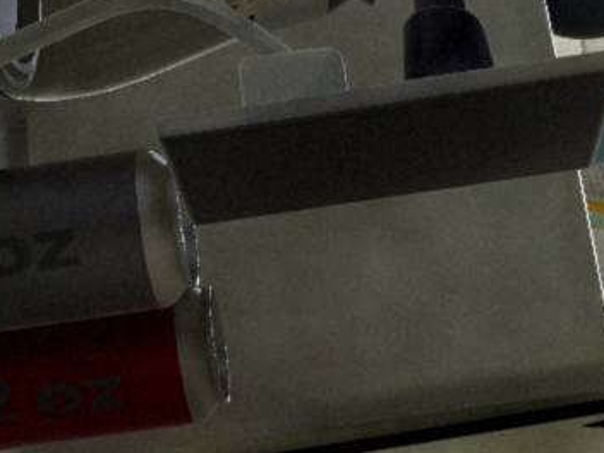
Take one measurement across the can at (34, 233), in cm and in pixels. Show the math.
Actual size ≈ 6.4 cm
Endpoints: (24, 166), (48, 324)
Size in pixels = √((48 - 24)² + (324 - 166)²) = 160 px
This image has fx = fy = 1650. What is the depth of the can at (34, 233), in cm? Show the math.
Distance = focal length × actual size / size in pixels = 1650 × 6.4 / 160 = 66.0 cm
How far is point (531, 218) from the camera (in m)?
0.853
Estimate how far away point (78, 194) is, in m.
0.649
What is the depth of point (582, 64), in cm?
39.6
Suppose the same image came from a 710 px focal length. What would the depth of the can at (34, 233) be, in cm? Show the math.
Distance = focal length × actual size / size in pixels = 710 × 6.4 / 160 = 28.4 cm
